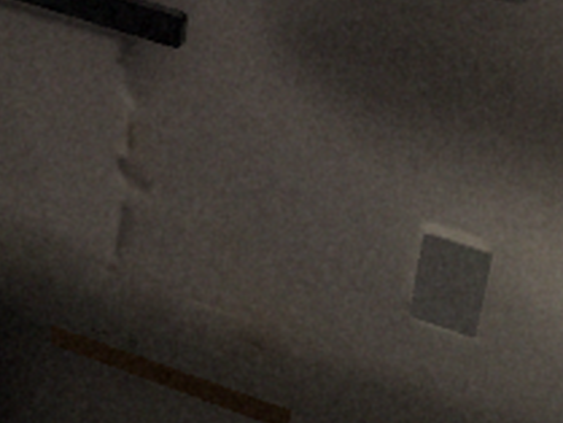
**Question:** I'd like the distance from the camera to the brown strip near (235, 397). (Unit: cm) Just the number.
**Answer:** 185

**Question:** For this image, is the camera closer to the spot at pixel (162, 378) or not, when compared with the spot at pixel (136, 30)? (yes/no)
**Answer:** no

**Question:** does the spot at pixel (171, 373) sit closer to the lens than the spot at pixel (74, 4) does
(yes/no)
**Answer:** no

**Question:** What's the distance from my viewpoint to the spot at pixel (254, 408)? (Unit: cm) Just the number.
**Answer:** 185

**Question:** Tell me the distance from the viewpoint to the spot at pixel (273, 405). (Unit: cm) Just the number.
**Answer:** 184

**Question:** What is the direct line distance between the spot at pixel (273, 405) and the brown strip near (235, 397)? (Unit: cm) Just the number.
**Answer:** 5

